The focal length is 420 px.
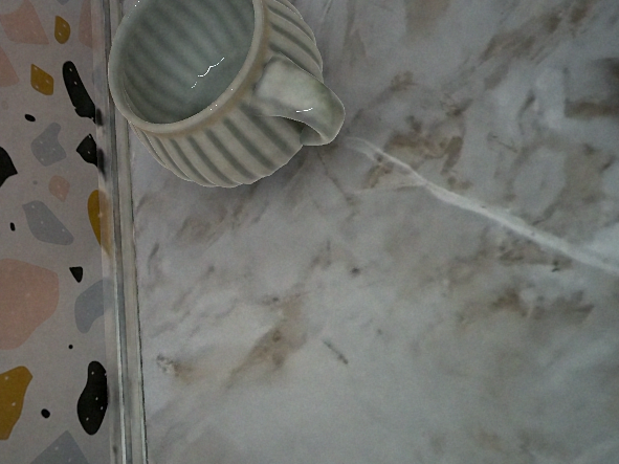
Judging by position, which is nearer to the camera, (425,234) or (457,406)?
(457,406)

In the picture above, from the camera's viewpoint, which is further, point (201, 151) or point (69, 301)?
point (69, 301)

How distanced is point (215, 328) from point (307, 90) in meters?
0.141

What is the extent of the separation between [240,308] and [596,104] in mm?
201

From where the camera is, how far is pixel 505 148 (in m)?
0.207

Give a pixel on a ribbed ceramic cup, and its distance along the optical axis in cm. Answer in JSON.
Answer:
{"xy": [175, 50], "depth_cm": 25.5}

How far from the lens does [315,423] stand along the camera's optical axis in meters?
0.210

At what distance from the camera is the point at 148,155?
0.288m

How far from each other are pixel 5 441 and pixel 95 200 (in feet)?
0.611

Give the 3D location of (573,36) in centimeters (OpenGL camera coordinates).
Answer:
(12.3, 9.2, -20.7)

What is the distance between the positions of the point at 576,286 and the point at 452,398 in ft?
0.237

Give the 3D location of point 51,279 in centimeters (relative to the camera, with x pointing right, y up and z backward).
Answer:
(-18.3, -3.4, -29.3)

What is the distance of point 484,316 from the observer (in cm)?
19.4

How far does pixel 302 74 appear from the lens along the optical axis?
183mm

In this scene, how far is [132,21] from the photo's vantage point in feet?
0.702

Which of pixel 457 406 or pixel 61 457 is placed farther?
pixel 61 457

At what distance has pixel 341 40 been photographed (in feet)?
0.827

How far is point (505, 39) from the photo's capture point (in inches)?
8.59
